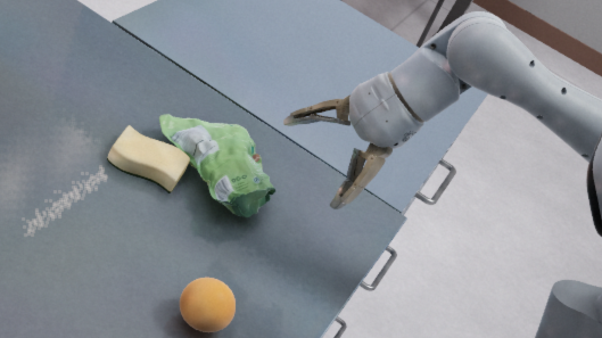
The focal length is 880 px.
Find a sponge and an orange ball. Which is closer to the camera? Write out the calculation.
Sponge: at (153, 169), depth ≈ 125.9 cm
Orange ball: at (200, 295), depth ≈ 105.1 cm
Depths: 105.1 < 125.9
Closer: orange ball
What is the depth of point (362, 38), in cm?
188.6
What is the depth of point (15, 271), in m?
1.060
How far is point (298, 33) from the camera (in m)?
1.802
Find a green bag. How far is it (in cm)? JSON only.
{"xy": [233, 179], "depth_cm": 125.5}
